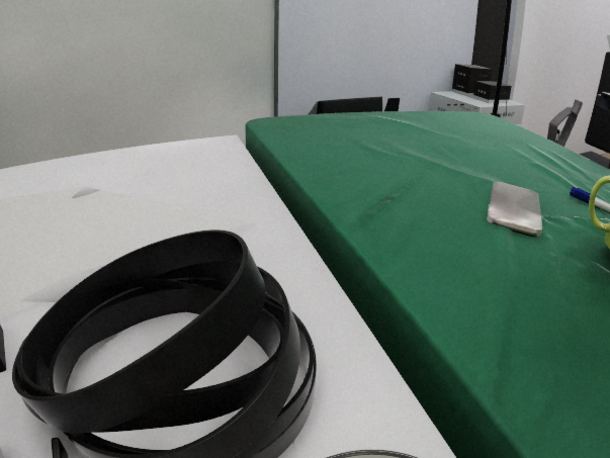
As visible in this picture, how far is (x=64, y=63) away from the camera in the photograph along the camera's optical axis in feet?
3.849

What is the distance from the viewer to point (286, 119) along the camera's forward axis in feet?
2.882

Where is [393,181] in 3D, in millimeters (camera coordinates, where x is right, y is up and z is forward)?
(127, 69, 599)

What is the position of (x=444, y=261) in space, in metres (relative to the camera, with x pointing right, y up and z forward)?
(0.144, -0.033, 0.418)

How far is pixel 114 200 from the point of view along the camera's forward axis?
22.73 inches

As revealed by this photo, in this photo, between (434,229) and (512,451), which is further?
(434,229)

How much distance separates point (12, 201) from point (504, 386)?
710 mm

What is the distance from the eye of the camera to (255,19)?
4.762ft

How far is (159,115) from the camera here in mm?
1438

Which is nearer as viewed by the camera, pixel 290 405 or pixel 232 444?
pixel 232 444

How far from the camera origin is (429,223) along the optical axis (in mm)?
489

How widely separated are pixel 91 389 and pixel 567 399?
12.53 inches

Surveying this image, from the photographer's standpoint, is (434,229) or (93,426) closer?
(93,426)

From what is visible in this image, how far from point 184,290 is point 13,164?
1270 millimetres

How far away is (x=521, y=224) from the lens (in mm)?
474

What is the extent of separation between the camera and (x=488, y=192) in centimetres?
57.6

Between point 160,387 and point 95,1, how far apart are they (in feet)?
4.557
